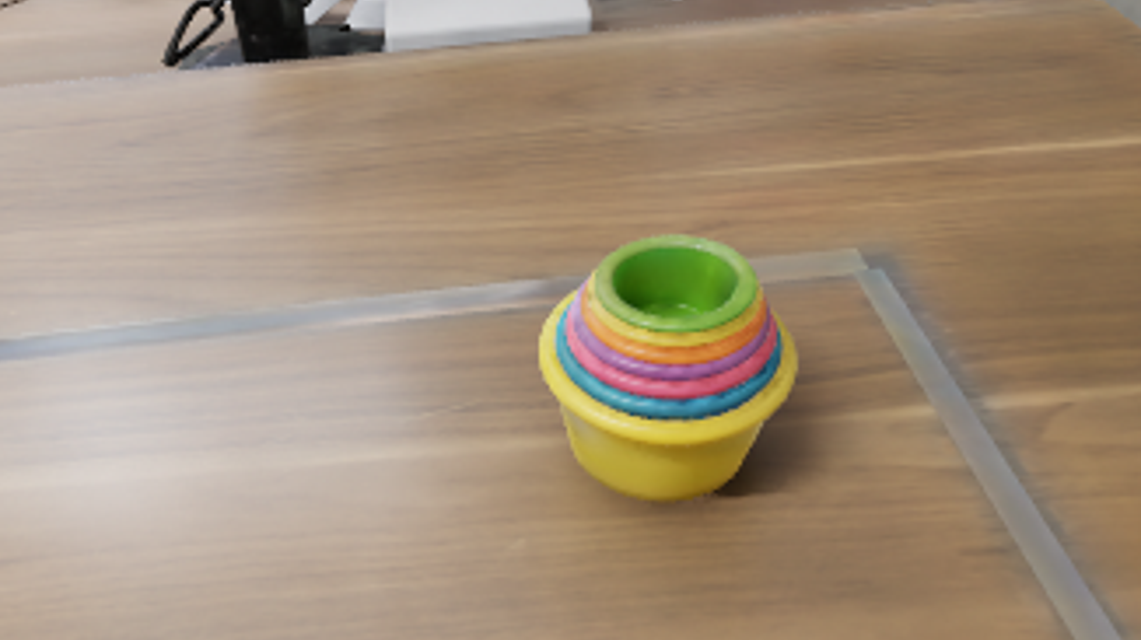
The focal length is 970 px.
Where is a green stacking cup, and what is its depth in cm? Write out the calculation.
Position in the image: (631, 278)
Opposite edges: (595, 283), (758, 283)
Apparent size = 758 - 595 = 163 px
Actual size ≈ 5.1 cm
Depth = focal length · actual size / apparent size = 970 · 5.1 / 163 = 30.3 cm
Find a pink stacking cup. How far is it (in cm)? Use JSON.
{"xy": [736, 379], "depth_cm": 30.6}
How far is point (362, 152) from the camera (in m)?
0.533
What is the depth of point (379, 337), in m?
0.421
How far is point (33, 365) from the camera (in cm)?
42.4
